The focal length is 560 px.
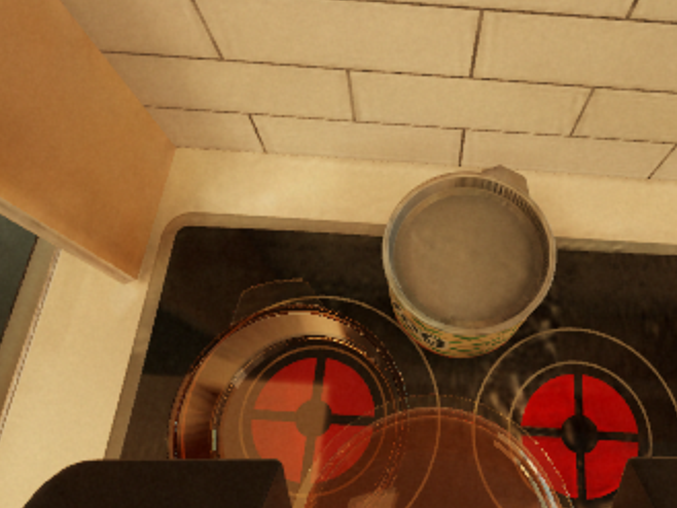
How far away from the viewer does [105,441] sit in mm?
262

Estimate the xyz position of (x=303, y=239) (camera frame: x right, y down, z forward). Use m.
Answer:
(-0.014, -0.007, 0.276)

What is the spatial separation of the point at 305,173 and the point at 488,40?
12.6 centimetres

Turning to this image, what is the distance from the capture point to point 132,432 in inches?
10.13

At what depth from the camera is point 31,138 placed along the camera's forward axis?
210 millimetres

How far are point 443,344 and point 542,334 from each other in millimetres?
54

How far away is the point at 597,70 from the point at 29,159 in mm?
203

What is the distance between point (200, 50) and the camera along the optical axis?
0.749 ft

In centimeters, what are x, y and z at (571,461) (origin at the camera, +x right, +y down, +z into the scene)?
(9.9, 8.8, 22.5)

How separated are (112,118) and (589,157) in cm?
21.3

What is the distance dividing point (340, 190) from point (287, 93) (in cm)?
6.0

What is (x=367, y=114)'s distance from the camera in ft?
0.824

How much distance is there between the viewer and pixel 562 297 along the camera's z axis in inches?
9.79

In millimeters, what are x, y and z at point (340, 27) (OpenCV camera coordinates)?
(2, -81, 202)

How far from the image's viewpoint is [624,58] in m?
0.189

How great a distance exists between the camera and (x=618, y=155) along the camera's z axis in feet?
0.819

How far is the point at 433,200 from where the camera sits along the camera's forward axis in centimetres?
22.4
